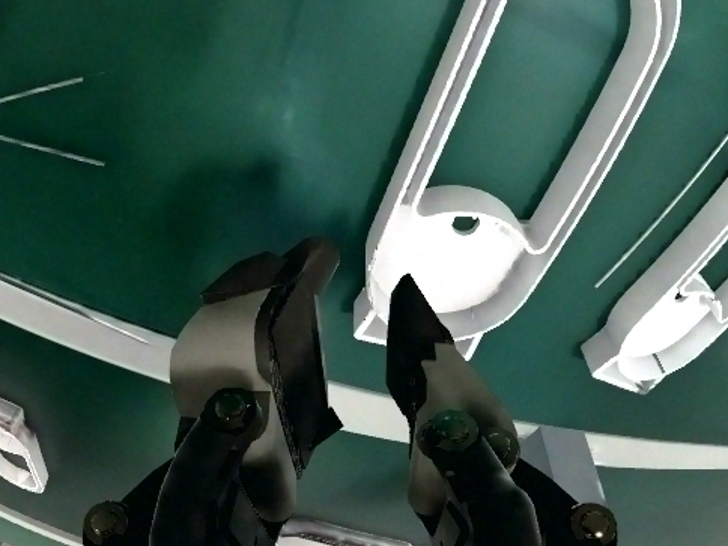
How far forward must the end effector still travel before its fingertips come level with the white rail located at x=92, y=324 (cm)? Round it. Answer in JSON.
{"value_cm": 4}

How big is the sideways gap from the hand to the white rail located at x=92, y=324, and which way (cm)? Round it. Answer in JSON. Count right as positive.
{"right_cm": -13}

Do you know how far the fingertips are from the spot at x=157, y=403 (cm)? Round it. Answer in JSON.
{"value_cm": 19}

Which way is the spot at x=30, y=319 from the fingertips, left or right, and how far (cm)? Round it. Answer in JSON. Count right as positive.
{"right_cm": -17}

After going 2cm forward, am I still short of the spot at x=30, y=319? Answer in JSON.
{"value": true}

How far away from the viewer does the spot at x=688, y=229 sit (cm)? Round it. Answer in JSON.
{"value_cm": 16}

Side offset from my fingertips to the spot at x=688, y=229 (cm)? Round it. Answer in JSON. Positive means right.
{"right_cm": 14}

